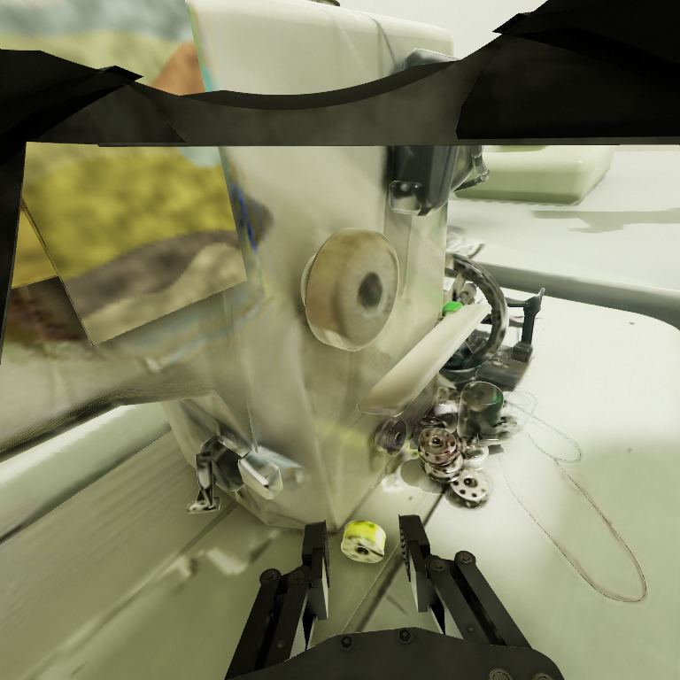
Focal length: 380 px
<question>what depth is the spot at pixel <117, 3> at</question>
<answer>That's 7.6 centimetres.</answer>
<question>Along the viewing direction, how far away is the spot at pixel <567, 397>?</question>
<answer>Its depth is about 27.3 centimetres.</answer>
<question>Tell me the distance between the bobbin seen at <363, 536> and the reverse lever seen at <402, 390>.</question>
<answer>The distance is about 7.2 centimetres.</answer>
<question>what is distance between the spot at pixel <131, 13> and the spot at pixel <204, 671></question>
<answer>Straight line: 21.3 centimetres.</answer>
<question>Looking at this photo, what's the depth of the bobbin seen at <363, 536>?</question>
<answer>17.6 centimetres or so.</answer>
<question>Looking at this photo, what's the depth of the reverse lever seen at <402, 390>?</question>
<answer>Around 16.2 centimetres.</answer>
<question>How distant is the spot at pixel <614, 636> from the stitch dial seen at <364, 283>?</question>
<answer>About 17.3 centimetres apart.</answer>
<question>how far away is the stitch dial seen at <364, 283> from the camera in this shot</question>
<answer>12.7 centimetres.</answer>
